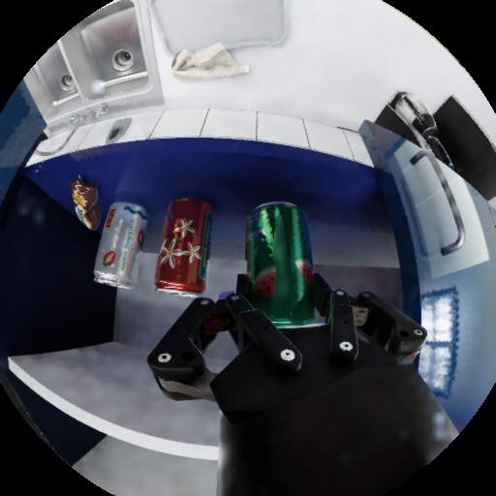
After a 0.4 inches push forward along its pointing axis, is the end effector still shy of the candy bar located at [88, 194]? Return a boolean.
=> True
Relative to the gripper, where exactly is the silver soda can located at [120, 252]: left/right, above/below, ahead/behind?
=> Left 6.6 inches; up 0.8 inches; forward 1.0 inches
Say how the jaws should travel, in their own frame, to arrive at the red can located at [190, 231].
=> Left 3.3 inches; up 1.6 inches; forward 1.3 inches
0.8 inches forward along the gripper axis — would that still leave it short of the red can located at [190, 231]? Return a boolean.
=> True
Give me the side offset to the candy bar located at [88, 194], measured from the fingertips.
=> Left 8.1 inches
